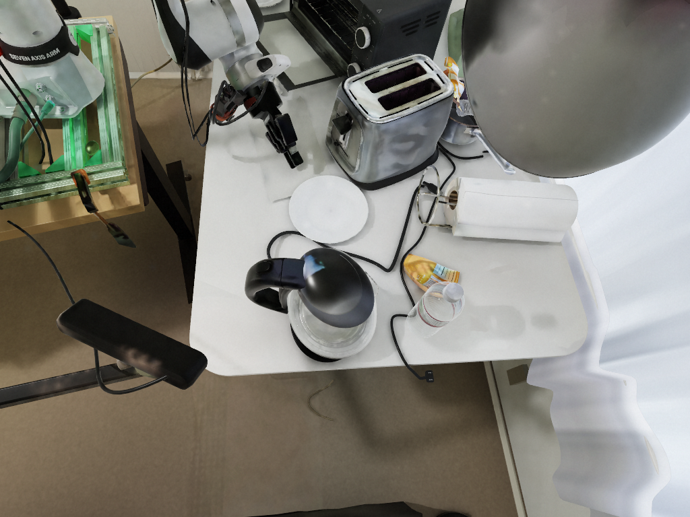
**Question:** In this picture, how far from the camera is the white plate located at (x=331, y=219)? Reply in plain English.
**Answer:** Somewhere near 82.9 cm.

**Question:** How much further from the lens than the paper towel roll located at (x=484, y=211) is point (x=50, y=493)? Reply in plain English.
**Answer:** Close to 44.1 cm.

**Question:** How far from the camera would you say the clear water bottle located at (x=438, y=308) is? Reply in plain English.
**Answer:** 59.5 cm.

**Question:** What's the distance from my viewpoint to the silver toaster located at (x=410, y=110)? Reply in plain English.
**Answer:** I'd say 73.2 cm.

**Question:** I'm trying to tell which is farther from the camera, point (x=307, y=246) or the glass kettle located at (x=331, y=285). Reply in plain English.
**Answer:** Point (x=307, y=246) is deeper.

